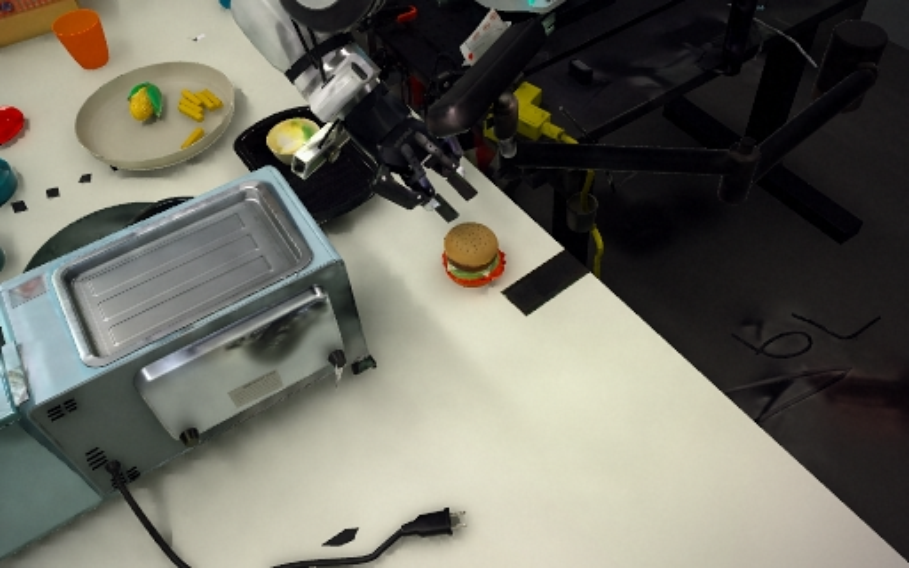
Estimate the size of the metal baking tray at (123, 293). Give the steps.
Real span ≈ 23.0 cm
Opposite edges: (67, 322), (285, 216)
Span in the image = √((285 − 67)² + (322 − 216)²) = 242 px
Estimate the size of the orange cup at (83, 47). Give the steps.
Real span ≈ 10.3 cm
Opposite edges: (71, 10), (90, 68)
Span in the image = √((90 − 71)² + (68 − 10)²) = 61 px
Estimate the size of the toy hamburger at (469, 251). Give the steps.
Real span ≈ 8.3 cm
Opposite edges: (456, 225), (485, 283)
Span in the image = √((485 − 456)² + (283 − 225)²) = 65 px
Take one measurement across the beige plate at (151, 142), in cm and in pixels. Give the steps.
Real span ≈ 24.8 cm
Opposite edges: (76, 136), (234, 96)
Span in the image = √((234 − 76)² + (136 − 96)²) = 163 px
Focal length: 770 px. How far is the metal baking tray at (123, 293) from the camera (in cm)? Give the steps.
Depth = focal length × real span / span in the image = 770 × 23.0 / 242 = 73.2 cm
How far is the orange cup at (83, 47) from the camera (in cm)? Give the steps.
Depth = focal length × real span / span in the image = 770 × 10.3 / 61 = 130.0 cm
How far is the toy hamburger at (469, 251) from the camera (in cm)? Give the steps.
Depth = focal length × real span / span in the image = 770 × 8.3 / 65 = 98.3 cm
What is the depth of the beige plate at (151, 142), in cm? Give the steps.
Depth = focal length × real span / span in the image = 770 × 24.8 / 163 = 117.2 cm
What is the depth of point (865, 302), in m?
1.87
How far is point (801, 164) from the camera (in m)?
2.19
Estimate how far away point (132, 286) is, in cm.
77.7
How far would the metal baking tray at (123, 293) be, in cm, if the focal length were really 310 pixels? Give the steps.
Depth = focal length × real span / span in the image = 310 × 23.0 / 242 = 29.5 cm
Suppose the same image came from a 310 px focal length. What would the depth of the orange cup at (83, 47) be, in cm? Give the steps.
Depth = focal length × real span / span in the image = 310 × 10.3 / 61 = 52.3 cm
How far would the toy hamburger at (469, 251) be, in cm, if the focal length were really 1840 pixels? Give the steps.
Depth = focal length × real span / span in the image = 1840 × 8.3 / 65 = 235.0 cm
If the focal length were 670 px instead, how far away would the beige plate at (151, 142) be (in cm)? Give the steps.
Depth = focal length × real span / span in the image = 670 × 24.8 / 163 = 101.9 cm
